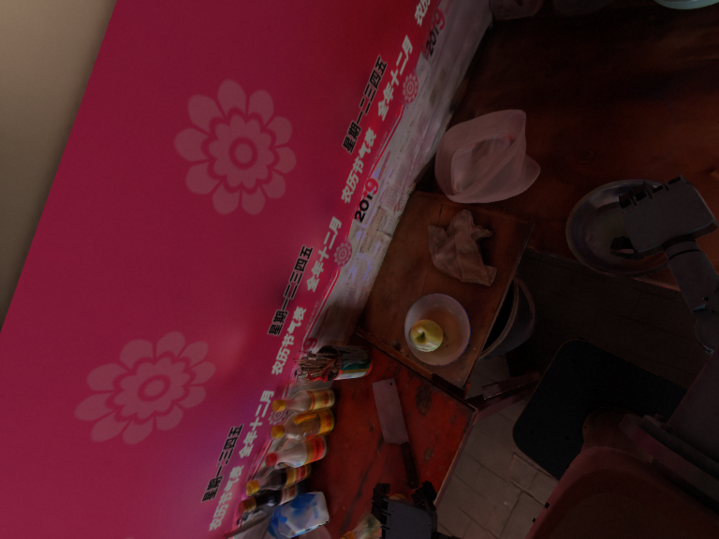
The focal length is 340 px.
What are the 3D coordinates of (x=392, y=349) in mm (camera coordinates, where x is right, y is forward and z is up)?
(103, 1056, -249)

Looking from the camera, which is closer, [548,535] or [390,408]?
[548,535]

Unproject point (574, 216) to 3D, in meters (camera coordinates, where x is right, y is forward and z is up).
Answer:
(0.524, 0.828, 0.129)

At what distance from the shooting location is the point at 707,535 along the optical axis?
0.875 ft

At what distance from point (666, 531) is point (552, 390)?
1.05 metres

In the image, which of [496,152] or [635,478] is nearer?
[635,478]

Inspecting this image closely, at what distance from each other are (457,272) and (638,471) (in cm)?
65.7

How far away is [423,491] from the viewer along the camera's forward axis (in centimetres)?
67.3

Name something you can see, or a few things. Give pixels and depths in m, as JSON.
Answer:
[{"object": "white blue packet", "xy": [295, 515], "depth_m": 1.057}, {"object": "cleaver", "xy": [389, 415], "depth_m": 1.001}, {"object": "large translucent plastic bag", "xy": [481, 167], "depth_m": 0.837}, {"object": "beige cloth", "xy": [460, 240], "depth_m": 0.954}, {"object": "utensil holder can", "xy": [350, 367], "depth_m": 0.991}]

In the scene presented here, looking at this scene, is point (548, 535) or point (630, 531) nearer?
point (630, 531)

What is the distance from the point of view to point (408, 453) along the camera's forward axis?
93.9 cm

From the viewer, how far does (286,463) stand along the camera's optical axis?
1.02m

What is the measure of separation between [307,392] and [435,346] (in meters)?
0.41

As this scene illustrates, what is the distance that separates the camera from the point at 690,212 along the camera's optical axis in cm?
55.3

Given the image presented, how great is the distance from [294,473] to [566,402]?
945 mm

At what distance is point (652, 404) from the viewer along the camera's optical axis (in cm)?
105.0

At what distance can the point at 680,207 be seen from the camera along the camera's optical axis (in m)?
0.57

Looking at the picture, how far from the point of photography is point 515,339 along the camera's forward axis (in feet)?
3.51
